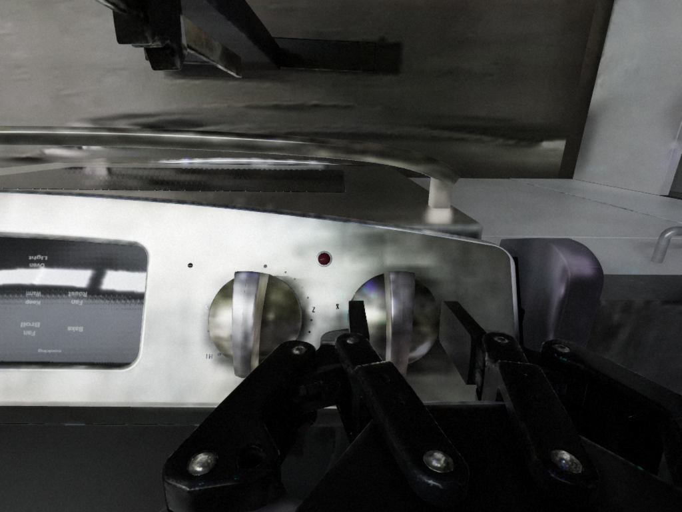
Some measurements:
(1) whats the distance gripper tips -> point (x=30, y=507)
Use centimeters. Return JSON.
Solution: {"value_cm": 27.8}
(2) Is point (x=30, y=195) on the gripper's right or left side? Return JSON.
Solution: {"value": "left"}
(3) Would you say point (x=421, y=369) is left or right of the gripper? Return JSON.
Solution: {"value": "right"}
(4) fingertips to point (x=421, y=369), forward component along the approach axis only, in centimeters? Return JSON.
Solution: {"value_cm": 1.8}
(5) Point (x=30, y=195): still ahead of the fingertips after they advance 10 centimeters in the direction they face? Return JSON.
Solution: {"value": false}
